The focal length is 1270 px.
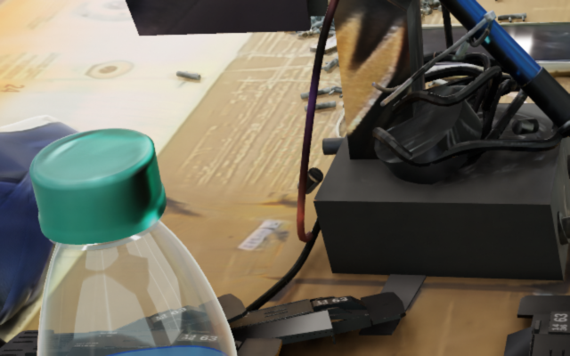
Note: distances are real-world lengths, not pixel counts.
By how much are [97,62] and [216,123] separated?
0.575 feet

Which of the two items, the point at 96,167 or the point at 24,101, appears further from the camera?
the point at 24,101

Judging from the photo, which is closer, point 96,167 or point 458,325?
point 96,167

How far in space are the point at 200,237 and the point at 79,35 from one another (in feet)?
1.276

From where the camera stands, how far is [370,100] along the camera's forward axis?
0.688 m

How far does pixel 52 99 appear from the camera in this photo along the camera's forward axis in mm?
961

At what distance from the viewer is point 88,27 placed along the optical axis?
3.592 ft

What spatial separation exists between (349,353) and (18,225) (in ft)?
0.705

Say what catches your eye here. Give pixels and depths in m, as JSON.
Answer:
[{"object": "black cable", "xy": [285, 282], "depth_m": 0.671}, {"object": "dark cable", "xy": [378, 133], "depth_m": 0.678}, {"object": "black plastic component", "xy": [388, 307], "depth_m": 0.625}]

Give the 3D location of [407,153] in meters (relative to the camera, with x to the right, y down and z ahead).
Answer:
(0.064, -0.013, 0.662)

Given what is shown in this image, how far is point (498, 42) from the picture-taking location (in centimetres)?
66.9

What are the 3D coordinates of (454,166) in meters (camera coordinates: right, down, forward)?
(0.089, -0.006, 0.665)

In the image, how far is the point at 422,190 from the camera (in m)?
0.668

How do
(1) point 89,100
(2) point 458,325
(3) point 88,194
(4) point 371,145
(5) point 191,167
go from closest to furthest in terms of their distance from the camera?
(3) point 88,194 < (2) point 458,325 < (4) point 371,145 < (5) point 191,167 < (1) point 89,100

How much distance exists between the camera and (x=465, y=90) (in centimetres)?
64.6

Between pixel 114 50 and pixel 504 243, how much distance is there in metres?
0.478

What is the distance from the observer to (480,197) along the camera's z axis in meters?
0.653

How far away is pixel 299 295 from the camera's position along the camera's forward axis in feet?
2.223
